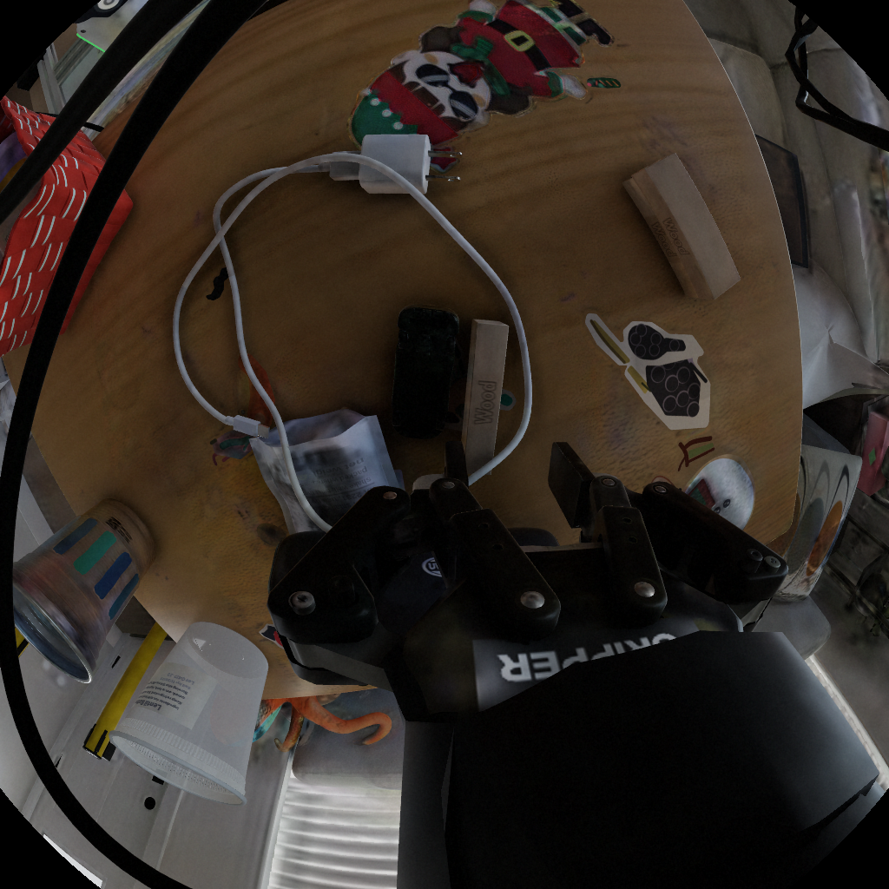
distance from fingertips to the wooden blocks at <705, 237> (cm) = 15.4
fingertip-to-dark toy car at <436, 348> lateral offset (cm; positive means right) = -3.0
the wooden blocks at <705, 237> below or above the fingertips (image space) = above
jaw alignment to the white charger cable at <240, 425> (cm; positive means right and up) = (-13.6, +0.9)
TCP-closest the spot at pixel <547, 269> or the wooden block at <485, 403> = wooden block at <485, 403>
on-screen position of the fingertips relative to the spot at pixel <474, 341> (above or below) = below
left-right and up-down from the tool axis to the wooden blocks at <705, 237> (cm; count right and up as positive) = (+10.4, +11.2)
